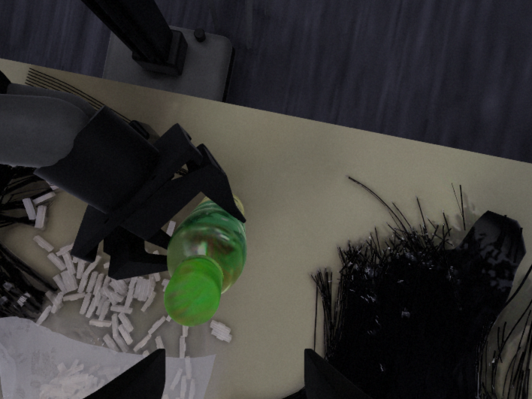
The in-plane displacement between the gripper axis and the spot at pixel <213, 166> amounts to 2 centimetres to the left and 8 centimetres up.
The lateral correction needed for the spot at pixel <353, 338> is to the right.
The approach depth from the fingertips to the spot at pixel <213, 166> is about 6 centimetres.
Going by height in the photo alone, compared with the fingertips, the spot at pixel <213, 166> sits higher.
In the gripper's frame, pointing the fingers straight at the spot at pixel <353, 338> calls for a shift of 16 centimetres to the right and 16 centimetres down.
